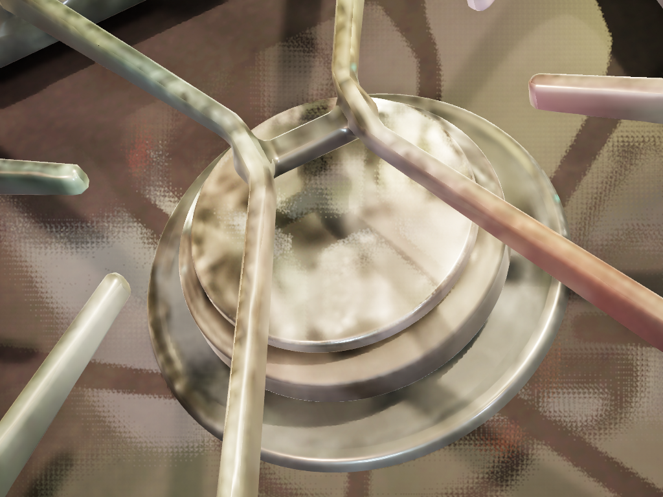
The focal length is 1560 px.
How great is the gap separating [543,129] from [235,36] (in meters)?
0.093

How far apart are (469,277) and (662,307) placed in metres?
0.064

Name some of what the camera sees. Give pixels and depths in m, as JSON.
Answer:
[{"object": "grate", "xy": [581, 270], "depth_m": 0.300}]

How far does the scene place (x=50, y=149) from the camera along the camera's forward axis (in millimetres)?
420

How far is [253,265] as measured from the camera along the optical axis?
317 millimetres

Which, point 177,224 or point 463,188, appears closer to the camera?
point 463,188

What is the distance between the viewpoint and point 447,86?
1.319 ft

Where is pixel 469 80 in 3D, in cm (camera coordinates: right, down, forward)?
(3.5, -4.3, 40.1)

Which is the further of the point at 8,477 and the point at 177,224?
the point at 177,224

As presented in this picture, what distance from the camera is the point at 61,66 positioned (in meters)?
0.435

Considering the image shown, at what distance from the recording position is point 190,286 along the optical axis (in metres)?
0.364

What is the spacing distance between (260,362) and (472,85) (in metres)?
0.122

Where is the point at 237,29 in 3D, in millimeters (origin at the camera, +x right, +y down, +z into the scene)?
(-26, -60, 428)

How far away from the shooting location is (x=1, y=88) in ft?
1.429

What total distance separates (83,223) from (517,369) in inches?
4.86

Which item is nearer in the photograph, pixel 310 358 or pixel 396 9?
pixel 310 358

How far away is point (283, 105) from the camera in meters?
0.410

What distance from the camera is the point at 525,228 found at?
307 mm
